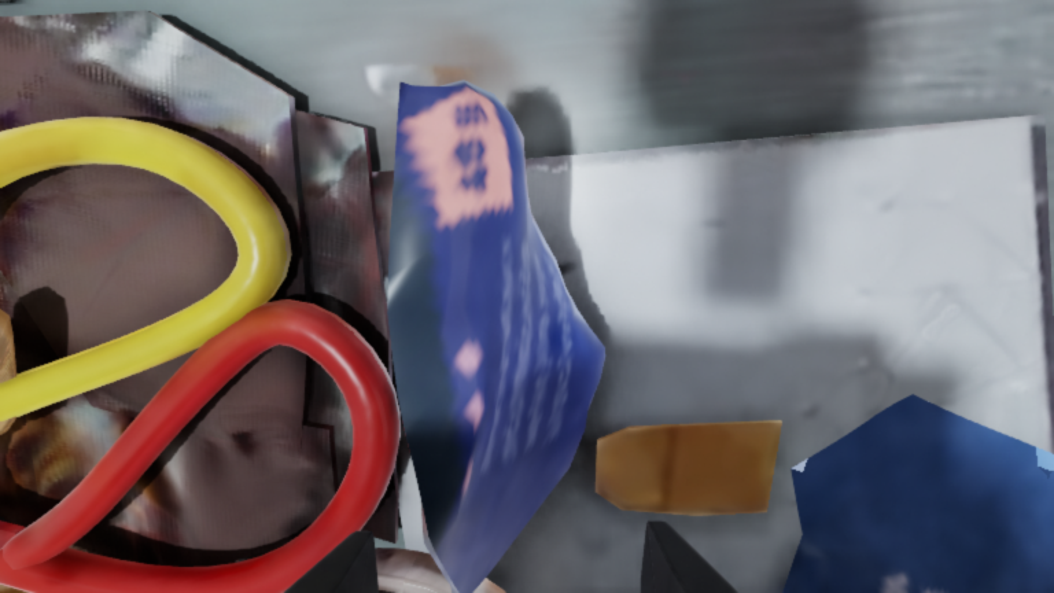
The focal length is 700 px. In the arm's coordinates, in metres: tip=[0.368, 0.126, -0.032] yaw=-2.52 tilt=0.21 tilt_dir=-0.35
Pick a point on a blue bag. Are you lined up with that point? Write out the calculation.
Blue bag: pixel (529, 345)
Spot straight below the gripper: (533, 462)
Gap right in the picture ≈ 0.000 m
Gap up in the picture ≈ 0.029 m
Picture right, in the arm's axes = (cos(yaw), sin(yaw)) = (cos(-2.52), sin(-2.52)) = (-0.813, -0.582)
Picture up, in the arm's axes = (-sin(yaw), cos(yaw)) = (0.582, -0.813)
Move = gap right * picture right + gap up * picture up = 0.000 * (-0.813, -0.582) + 0.029 * (0.582, -0.813) = (0.017, -0.024) m
Target = tip + move = (0.368, 0.126) + (0.017, -0.024) = (0.385, 0.102) m
Distance to move = sqrt(0.017^2 + (-0.024)^2) = 0.029 m
Lined up (within 0.02 m)? 0.029 >= 0.02, so no
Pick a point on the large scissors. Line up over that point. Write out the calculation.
Large scissors: pixel (30, 559)
Spot straight below the gripper: (533, 462)
Gap right in the picture ≈ -0.118 m
Gap up in the picture ≈ -0.032 m
Picture right, in the arm's axes = (cos(yaw), sin(yaw)) = (cos(-2.52), sin(-2.52)) = (-0.813, -0.582)
Picture up, in the arm's axes = (-sin(yaw), cos(yaw)) = (0.582, -0.813)
Move = gap right * picture right + gap up * picture up = -0.118 * (-0.813, -0.582) + (-0.032) * (0.582, -0.813) = (0.077, 0.095) m
Target = tip + move = (0.368, 0.126) + (0.077, 0.095) = (0.445, 0.221) m
Distance to move = sqrt(0.077^2 + 0.095^2) = 0.122 m
Lined up already (within 0.02 m)? 0.122 >= 0.02, so no
